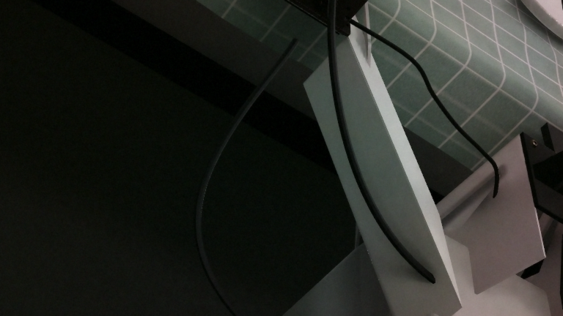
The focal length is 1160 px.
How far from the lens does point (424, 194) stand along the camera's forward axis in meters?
1.077

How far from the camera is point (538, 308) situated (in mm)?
1127

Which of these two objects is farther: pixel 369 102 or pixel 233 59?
pixel 233 59

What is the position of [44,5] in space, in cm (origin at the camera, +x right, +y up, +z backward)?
(-43.1, 27.8, -211.1)

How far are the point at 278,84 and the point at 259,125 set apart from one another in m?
0.098

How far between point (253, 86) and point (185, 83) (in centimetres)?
13.0

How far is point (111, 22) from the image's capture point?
2131 mm

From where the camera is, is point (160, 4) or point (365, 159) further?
point (160, 4)

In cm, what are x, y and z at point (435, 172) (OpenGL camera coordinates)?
(31.3, -3.1, -236.2)

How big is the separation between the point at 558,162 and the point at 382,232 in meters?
0.198

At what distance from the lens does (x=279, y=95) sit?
224.6 cm

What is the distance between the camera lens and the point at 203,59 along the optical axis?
85.79 inches

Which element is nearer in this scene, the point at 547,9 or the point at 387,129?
the point at 387,129

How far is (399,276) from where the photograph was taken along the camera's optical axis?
104.4 centimetres

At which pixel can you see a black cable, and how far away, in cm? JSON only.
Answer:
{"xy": [399, 248], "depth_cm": 101.4}

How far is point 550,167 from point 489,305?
151mm

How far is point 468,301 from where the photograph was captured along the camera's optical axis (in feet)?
3.475

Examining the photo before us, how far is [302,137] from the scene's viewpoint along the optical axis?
229.5 centimetres
